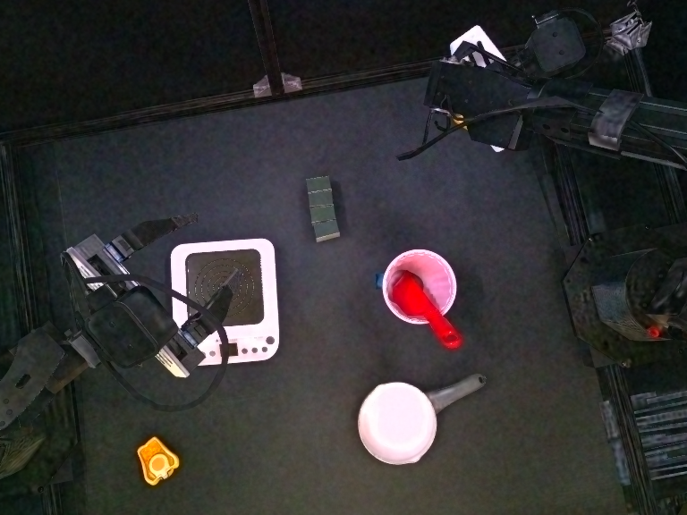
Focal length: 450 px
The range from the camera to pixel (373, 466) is 26.9 in.
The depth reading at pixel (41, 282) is 27.5 in.
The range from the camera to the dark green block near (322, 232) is 26.9 in.
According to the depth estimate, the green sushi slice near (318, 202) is 27.1 in from the camera.
